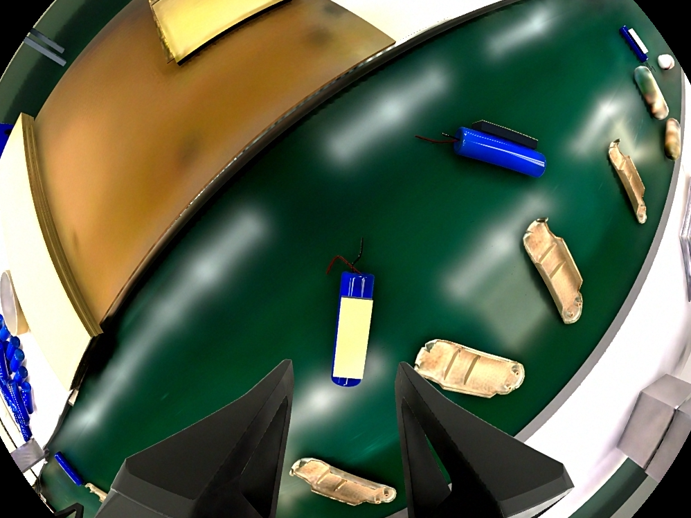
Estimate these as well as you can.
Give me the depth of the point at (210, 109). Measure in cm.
It's about 13.7 cm away.
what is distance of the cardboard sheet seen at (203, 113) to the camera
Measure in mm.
I'd estimate 138 mm.
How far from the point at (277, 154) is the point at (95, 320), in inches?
Around 7.7 in, point to point.
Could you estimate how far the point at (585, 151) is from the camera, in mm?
I'd estimate 155 mm.
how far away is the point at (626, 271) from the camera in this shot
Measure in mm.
The point at (626, 271) sits about 159 mm away.
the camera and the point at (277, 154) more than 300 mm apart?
No.
